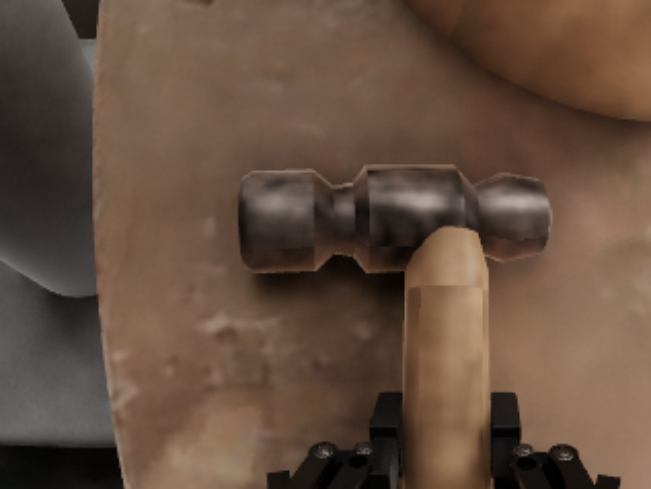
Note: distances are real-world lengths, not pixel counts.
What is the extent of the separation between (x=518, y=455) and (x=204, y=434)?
0.095m

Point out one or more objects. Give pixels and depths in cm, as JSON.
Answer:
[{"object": "hammer", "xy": [366, 224], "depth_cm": 17.4}]

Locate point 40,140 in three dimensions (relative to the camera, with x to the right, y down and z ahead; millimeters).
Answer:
(-185, -65, 379)

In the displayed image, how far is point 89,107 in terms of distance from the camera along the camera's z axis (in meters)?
0.434

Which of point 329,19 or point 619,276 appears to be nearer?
point 619,276

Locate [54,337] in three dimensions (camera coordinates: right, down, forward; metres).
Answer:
(-0.294, 0.094, 0.639)

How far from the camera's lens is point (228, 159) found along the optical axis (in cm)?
21.1

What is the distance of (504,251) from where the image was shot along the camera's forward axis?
181 mm

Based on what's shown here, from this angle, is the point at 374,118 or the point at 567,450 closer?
the point at 567,450

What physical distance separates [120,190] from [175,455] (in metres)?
0.086

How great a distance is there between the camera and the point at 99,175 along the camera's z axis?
0.207 meters

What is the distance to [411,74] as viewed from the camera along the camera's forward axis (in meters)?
0.223

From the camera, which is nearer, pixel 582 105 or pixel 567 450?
pixel 567 450

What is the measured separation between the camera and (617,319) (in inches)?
7.94

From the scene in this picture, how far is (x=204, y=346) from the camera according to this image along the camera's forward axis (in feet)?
0.637

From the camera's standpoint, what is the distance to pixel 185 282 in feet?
0.653

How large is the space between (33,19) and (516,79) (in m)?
0.263

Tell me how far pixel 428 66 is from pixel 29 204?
316mm
